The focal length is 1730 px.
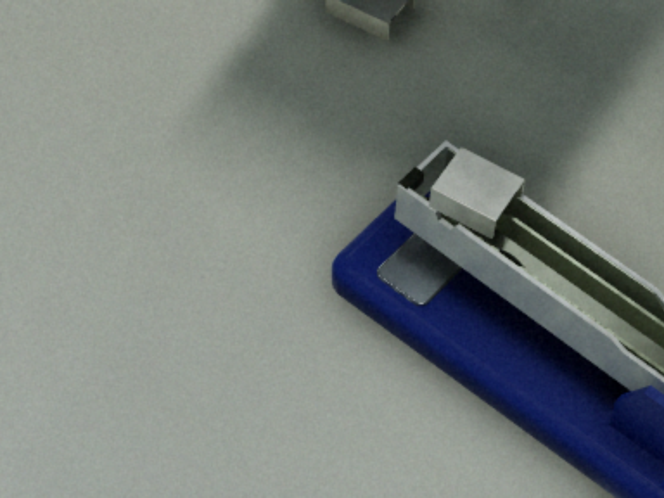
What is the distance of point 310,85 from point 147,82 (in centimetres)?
3.7

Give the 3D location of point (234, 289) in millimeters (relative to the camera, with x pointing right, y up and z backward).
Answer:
(-21, -9, -364)

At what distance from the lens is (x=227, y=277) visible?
0.366 meters

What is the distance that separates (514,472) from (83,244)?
0.104m

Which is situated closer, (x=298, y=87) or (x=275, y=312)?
(x=275, y=312)

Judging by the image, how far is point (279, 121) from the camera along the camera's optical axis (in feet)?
1.279

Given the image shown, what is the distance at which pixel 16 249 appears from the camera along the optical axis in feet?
1.215

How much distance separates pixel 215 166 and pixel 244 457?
0.238 ft

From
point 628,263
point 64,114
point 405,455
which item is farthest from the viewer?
point 64,114

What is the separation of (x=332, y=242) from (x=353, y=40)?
0.189 ft

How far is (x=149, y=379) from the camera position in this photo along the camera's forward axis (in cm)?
35.2

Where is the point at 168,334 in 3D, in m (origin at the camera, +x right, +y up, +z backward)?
(-0.034, -0.018, -0.358)

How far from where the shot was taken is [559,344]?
34.7cm

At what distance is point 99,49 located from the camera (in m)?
0.402

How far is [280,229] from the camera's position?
0.373m

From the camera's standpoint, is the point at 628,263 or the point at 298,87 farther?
the point at 298,87

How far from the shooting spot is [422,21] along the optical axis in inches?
16.01
